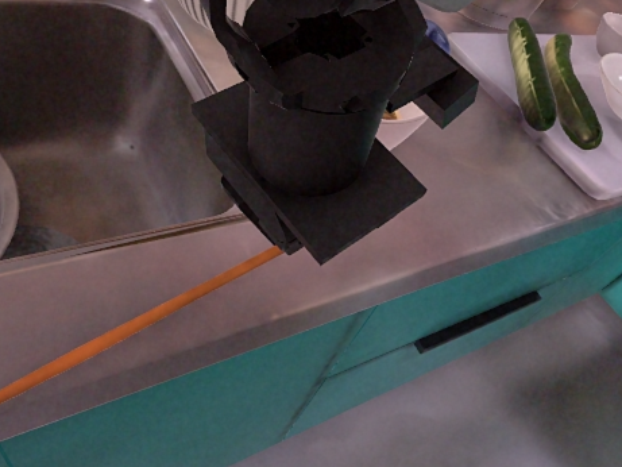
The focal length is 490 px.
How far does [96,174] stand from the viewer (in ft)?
2.107

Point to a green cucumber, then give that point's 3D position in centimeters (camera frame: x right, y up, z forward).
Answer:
(579, 114), at (32.5, 14.4, 59.4)

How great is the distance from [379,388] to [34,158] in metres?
0.722

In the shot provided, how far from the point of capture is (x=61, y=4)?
21.20 inches

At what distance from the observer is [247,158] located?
229 millimetres

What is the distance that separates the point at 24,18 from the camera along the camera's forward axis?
1.742 ft

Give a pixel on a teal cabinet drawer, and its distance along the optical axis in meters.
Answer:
(432,347), 0.811 meters

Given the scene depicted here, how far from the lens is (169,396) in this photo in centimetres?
48.6

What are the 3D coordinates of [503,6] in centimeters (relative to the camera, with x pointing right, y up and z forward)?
(30.2, 35.5, 77.2)

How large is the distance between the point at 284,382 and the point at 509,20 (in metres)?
0.663

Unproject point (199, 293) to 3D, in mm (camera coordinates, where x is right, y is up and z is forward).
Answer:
(-64, -34, 281)

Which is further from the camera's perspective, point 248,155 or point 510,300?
point 510,300

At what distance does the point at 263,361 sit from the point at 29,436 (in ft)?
0.734

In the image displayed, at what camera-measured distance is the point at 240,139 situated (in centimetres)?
23.4

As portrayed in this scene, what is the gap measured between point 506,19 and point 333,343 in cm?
58.9

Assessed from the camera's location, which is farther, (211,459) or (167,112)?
(211,459)

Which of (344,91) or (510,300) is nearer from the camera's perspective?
(344,91)

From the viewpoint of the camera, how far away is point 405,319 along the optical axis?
0.676 metres

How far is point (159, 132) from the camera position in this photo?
60.0 cm
